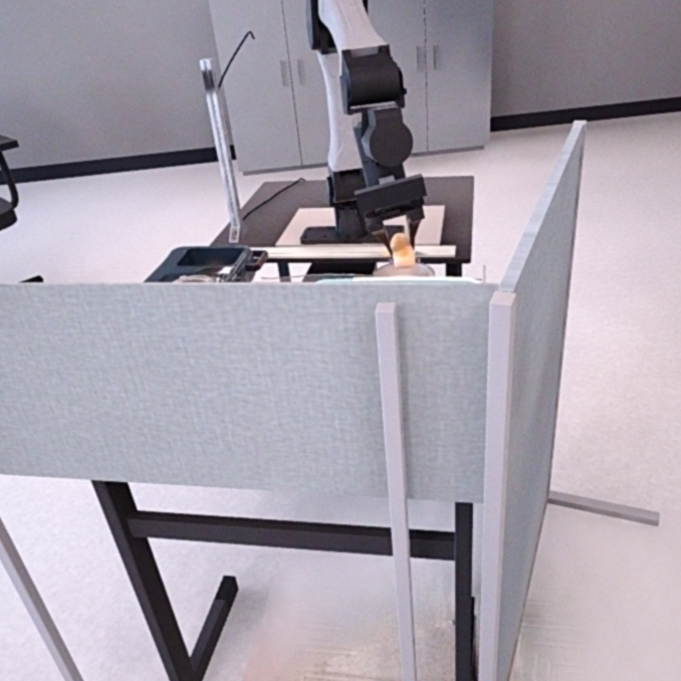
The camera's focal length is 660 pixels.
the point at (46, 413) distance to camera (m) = 0.86
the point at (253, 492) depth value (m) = 1.74
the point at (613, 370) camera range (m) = 2.06
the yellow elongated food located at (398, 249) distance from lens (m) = 1.00
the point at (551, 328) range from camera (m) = 1.10
